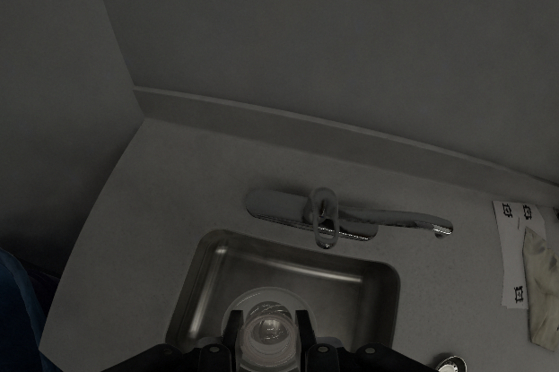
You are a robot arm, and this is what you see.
1. closer to the fingers: the faucet base plate at <275, 209> or the faucet lever handle at <323, 202>
The faucet lever handle, it's closer.
2. The faucet spout at <388, 220> right of the gripper?
yes
3. how far in front of the tool tip is the faucet spout at <388, 220>, along the approach
Answer in cm.
Something like 22.2 centimetres.
